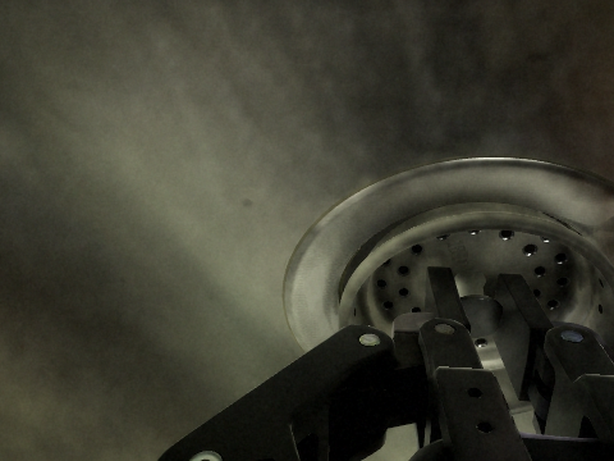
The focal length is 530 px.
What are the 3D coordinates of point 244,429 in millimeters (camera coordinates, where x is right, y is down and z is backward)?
(-10, 34, -91)

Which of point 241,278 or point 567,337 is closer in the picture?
point 567,337

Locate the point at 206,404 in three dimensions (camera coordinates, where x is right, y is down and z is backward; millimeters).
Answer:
(-35, 60, -189)

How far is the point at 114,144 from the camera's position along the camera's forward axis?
13.7 centimetres

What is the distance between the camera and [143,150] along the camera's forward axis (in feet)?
0.453

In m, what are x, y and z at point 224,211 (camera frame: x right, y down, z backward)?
(-0.023, -0.005, -0.150)

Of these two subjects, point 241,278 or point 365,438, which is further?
point 241,278

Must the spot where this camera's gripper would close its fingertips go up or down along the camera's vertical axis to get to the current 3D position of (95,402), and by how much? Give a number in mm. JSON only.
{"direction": "down", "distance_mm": 28}

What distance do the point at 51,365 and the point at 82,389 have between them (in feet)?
0.039

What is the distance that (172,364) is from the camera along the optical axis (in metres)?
0.178

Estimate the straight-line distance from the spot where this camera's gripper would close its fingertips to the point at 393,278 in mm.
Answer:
25

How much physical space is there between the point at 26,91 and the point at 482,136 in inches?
4.24

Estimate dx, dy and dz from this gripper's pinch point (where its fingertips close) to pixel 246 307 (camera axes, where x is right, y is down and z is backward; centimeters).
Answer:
(-7.2, 0.3, -0.9)

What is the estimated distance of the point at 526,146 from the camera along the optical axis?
0.412 feet

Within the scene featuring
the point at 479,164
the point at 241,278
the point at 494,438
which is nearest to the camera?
the point at 494,438

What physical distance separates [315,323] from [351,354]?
0.222 ft

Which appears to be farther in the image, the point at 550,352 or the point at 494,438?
the point at 550,352

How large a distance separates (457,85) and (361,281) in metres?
0.057

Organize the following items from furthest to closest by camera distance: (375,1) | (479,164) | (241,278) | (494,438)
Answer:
(241,278)
(479,164)
(375,1)
(494,438)

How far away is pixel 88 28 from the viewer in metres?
0.118

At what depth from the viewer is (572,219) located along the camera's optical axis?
0.460ft

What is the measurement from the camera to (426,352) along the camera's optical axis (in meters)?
0.113

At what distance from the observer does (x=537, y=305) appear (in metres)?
0.139

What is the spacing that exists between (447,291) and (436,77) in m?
0.061

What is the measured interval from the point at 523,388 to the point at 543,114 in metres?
0.069

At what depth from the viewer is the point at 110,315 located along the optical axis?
0.162 m
